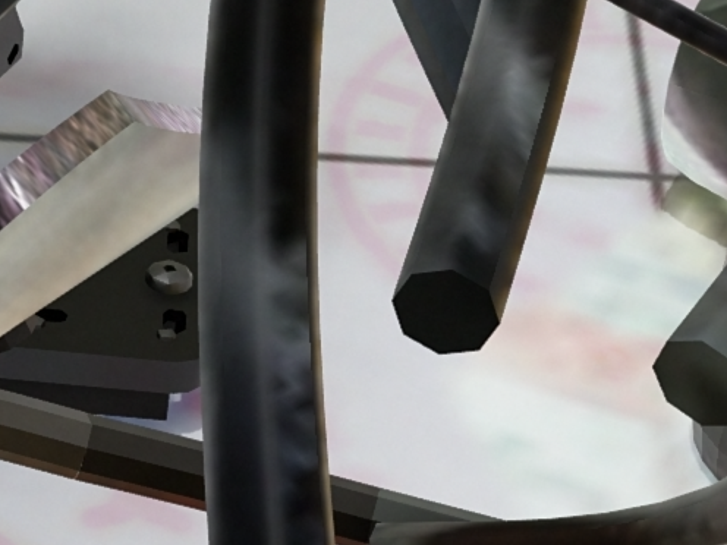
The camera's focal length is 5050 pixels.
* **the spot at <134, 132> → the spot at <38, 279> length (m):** 0.044
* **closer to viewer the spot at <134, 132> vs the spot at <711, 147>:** spot at <134, 132>
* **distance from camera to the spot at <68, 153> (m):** 0.462
